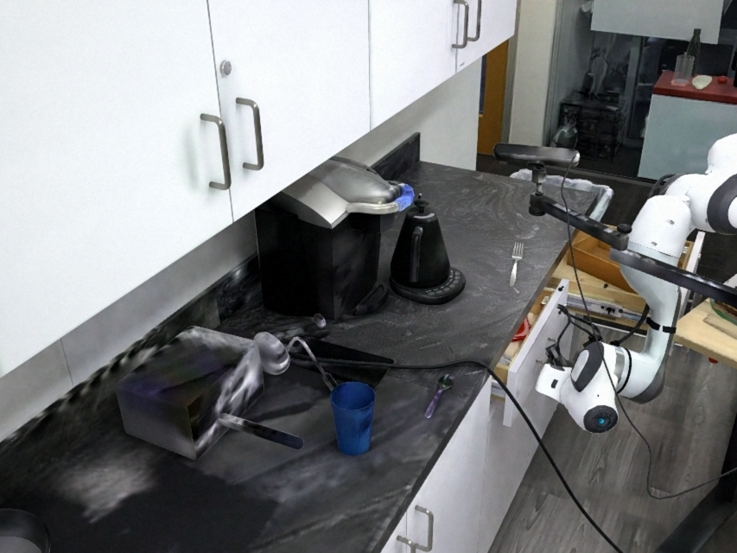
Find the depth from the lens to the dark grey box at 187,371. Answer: 141 centimetres
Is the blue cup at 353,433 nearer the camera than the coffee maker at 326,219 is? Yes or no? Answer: yes
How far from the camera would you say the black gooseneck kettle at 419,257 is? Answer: 180 centimetres
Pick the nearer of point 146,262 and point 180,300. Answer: point 146,262
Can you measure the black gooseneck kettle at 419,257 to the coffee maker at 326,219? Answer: 29 centimetres
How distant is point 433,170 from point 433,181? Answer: 9 centimetres
